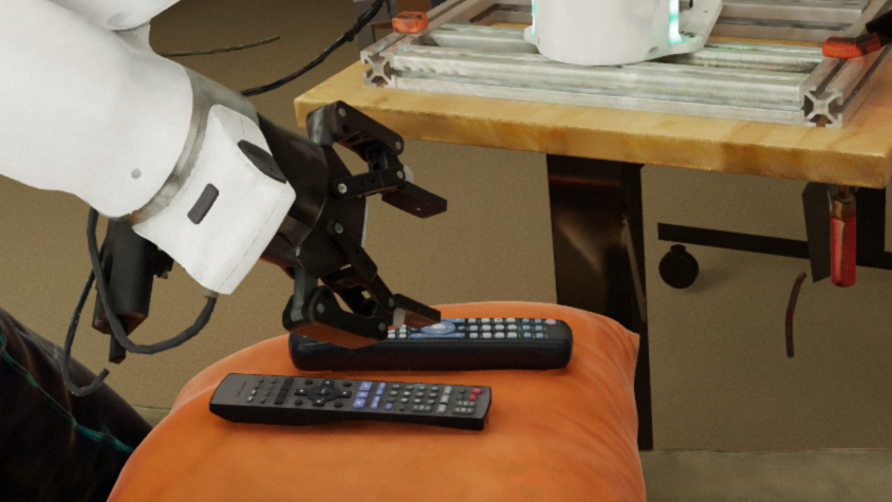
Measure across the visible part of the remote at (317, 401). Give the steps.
Real size ≈ 19.4 cm
Edge pixels: (211, 396), (491, 411)
Apparent size = √((491 − 211)² + (411 − 396)²) = 280 px
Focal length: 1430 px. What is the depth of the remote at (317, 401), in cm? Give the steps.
Depth = focal length × real size ÷ apparent size = 1430 × 19.4 ÷ 280 = 99.1 cm
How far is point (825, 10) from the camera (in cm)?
145.2
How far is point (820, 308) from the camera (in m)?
2.543
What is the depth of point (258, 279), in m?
2.840
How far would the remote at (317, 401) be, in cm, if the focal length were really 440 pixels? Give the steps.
Depth = focal length × real size ÷ apparent size = 440 × 19.4 ÷ 280 = 30.5 cm
